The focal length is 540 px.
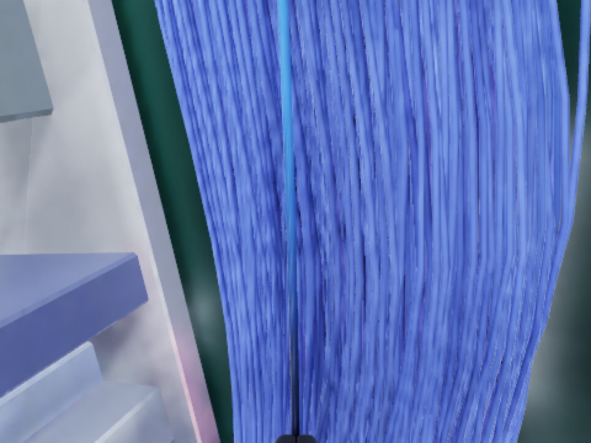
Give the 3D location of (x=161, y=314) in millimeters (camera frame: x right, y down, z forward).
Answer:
(-36, 25, 145)

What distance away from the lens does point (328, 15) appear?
0.310 ft

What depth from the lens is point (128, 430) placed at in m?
0.143

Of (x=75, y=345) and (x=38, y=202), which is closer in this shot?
(x=75, y=345)

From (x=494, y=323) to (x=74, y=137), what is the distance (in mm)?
110

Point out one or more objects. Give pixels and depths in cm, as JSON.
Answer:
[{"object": "blue wires", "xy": [278, 131], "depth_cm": 10.4}]

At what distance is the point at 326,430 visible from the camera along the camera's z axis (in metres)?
0.117

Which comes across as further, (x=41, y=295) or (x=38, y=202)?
(x=38, y=202)

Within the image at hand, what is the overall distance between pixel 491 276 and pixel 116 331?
10.6cm

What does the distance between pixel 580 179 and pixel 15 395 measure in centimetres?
14.2

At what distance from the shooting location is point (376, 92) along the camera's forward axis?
3.68 inches

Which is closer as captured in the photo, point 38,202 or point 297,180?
point 297,180

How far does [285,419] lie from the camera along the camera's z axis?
125 mm

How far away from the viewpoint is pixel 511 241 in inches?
3.93

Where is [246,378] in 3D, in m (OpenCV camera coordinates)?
(-0.012, 0.039, 0.132)

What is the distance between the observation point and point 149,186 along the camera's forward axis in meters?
0.141

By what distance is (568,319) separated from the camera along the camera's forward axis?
0.113 m

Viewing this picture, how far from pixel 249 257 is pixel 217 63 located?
1.64 inches
